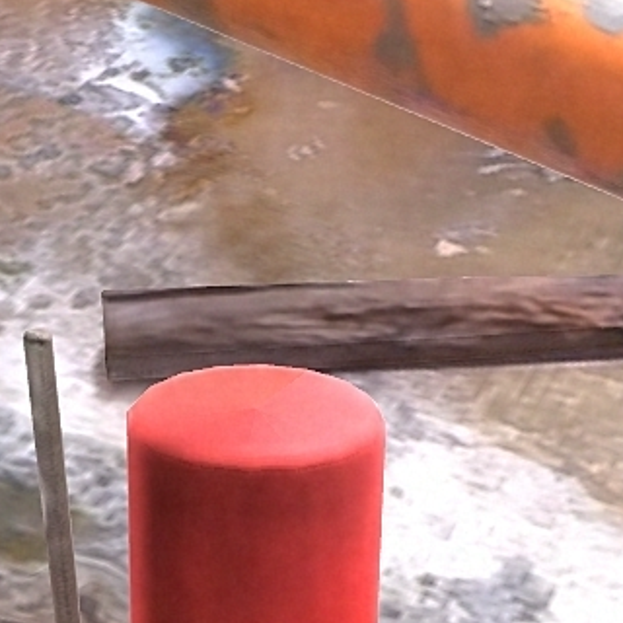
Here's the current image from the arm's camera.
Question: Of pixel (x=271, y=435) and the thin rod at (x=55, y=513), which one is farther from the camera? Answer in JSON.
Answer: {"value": "thin rod at (x=55, y=513)"}

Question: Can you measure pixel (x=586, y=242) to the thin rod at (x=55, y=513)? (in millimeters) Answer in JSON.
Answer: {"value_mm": 599}

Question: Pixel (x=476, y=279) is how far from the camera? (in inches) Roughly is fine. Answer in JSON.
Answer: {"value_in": 43}

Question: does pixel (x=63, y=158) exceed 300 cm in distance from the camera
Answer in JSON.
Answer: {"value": false}

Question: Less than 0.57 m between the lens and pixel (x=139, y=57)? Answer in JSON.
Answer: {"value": false}

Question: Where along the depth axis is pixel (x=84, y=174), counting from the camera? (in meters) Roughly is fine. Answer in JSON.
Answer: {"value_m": 1.25}

